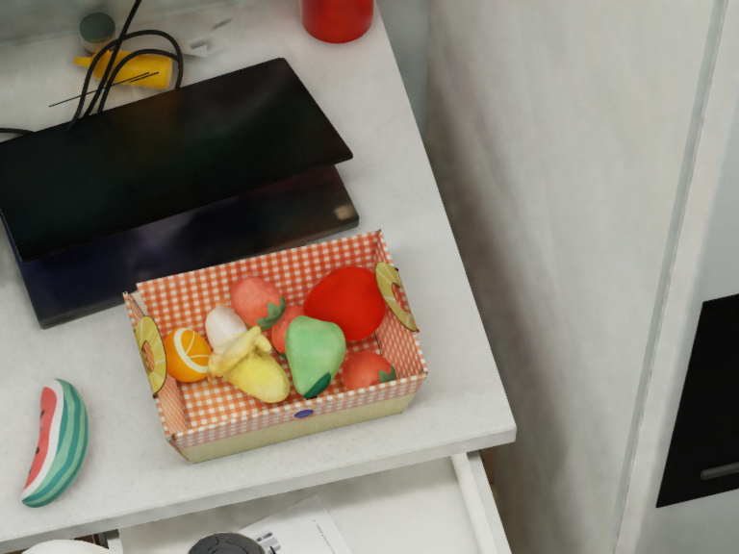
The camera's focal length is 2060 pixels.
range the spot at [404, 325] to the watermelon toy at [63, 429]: 35 cm
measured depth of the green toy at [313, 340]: 201 cm
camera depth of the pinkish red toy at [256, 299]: 205 cm
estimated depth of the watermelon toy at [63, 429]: 201 cm
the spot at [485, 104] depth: 224 cm
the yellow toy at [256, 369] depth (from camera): 204 cm
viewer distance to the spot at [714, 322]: 168 cm
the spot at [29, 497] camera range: 201 cm
